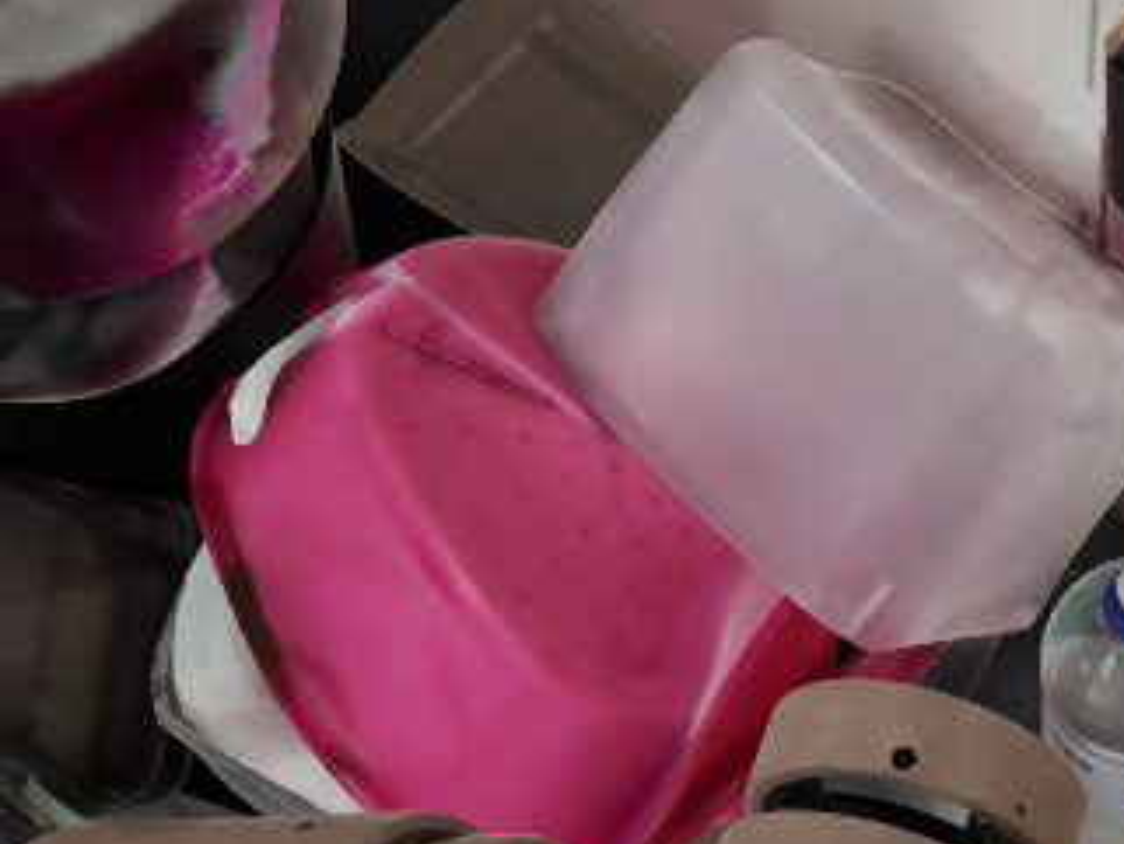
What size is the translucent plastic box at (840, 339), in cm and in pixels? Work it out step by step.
True span ≈ 17.4 cm
Edge pixels: (630, 175), (1088, 533)
Span in pixels = √((1088 - 630)² + (533 - 175)²) = 581 px
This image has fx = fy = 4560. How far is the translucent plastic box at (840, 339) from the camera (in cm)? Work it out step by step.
Distance = focal length · true span / span in pixels = 4560 · 17.4 / 581 = 136.6 cm
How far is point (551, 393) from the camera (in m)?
1.328
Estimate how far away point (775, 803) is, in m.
0.775
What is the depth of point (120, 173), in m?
1.262
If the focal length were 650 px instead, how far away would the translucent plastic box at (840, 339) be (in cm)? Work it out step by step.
Distance = focal length · true span / span in pixels = 650 · 17.4 / 581 = 19.5 cm
